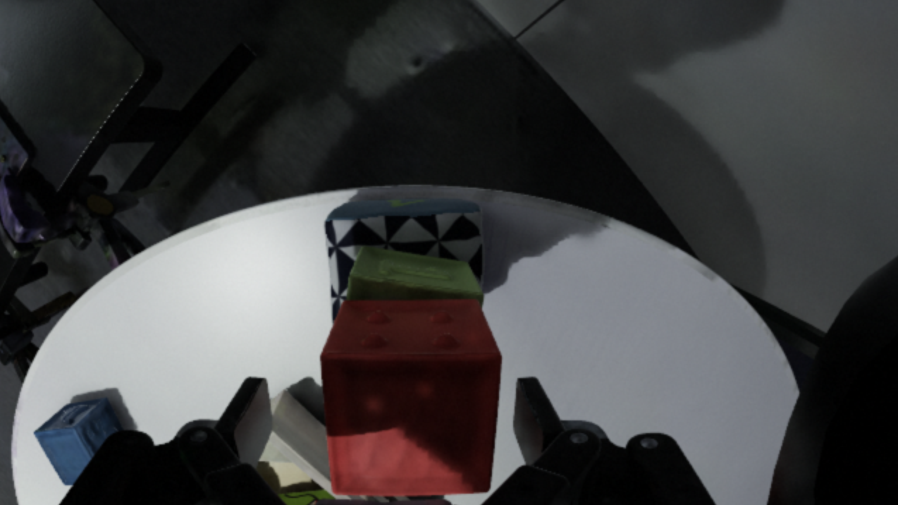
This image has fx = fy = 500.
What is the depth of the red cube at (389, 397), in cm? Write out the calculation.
Physical size ≈ 5.3 cm
Edge pixels: (322, 399), (498, 396)
Apparent size = √((498 - 322)² + (399 - 396)²) = 176 px
Depth = focal length · physical size / apparent size = 500 · 5.3 / 176 = 15.1 cm
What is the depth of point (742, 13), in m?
0.490
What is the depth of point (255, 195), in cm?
138.5
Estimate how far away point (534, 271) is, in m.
0.328
